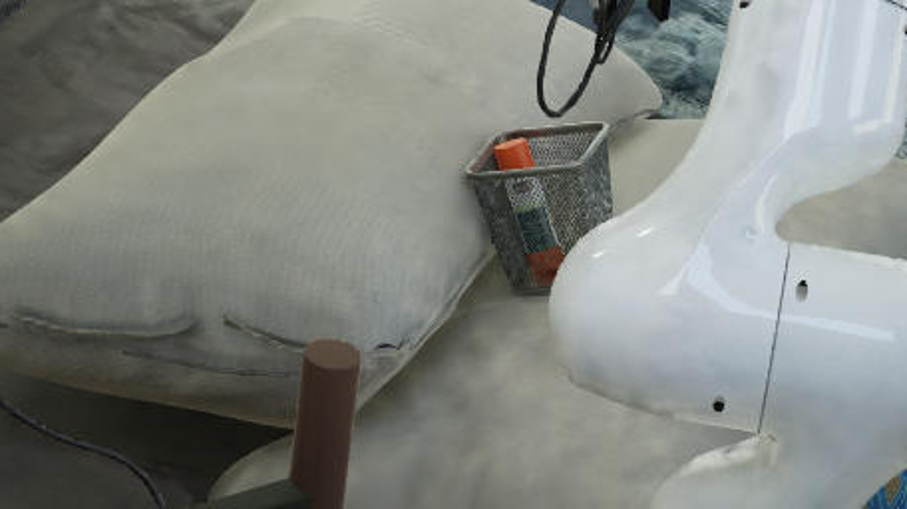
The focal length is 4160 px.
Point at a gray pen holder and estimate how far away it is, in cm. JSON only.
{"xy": [500, 243], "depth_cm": 323.6}
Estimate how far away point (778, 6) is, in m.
2.355
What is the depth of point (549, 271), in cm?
327.5
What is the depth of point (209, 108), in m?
3.250
